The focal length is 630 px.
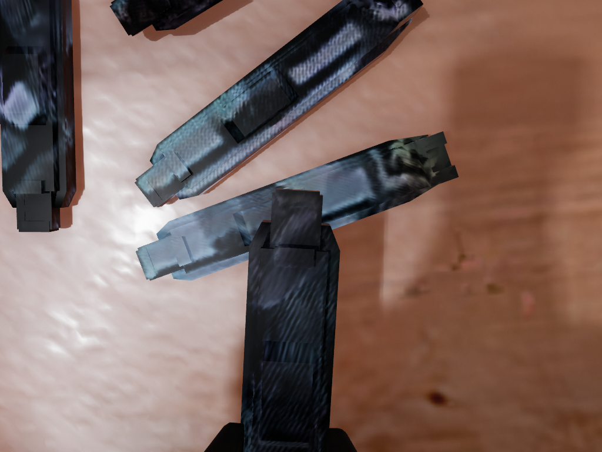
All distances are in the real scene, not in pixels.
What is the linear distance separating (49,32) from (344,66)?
2.71 inches

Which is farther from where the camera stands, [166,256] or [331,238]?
[166,256]

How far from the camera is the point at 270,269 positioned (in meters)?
0.103

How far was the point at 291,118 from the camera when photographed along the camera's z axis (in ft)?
0.486

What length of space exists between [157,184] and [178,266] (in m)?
0.020

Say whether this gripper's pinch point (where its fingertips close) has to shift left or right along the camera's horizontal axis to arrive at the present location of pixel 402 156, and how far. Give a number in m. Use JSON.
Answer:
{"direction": "right", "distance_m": 0.027}

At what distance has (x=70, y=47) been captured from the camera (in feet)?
0.498

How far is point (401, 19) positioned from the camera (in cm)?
13.7

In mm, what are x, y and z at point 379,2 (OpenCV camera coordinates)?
(18, -50, 140)

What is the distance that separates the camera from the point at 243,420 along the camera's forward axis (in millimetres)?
108

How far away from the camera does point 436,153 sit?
14.3 centimetres

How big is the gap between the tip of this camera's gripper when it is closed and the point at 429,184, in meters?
0.066

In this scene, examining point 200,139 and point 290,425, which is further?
point 200,139

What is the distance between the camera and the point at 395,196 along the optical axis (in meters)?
0.147

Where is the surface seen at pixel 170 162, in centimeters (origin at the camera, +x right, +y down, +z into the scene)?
(-3.0, -1.5, 14.5)

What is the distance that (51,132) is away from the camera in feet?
0.481

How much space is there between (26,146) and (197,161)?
4.0 centimetres

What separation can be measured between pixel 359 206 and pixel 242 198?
0.028 m

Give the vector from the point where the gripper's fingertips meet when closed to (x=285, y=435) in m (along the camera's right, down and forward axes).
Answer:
(0.000, -0.006, -0.008)

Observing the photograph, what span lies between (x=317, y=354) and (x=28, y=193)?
3.29 inches

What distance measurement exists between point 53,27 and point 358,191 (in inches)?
3.20

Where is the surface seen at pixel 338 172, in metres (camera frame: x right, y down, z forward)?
(0.009, -0.013, 0.147)

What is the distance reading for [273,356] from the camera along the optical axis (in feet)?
0.335

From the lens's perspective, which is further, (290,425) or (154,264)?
(154,264)
